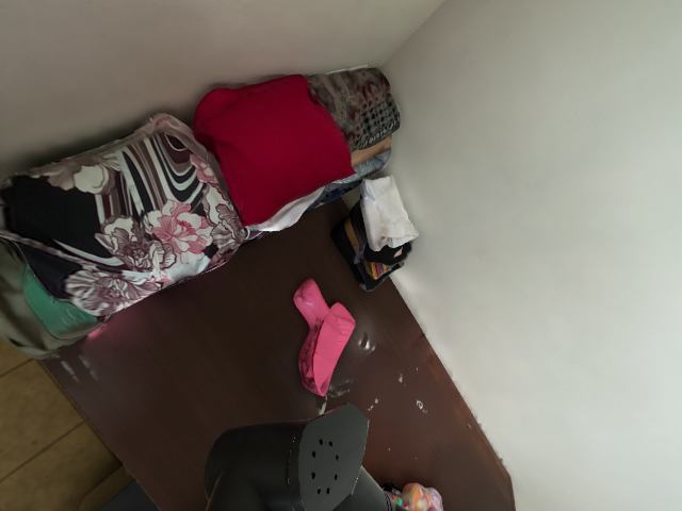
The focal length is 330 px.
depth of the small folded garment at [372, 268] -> It's roughly 36.3 inches from the lens.
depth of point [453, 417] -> It's roughly 43.1 inches from the lens.
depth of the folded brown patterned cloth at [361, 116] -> It's roughly 27.9 inches from the lens.
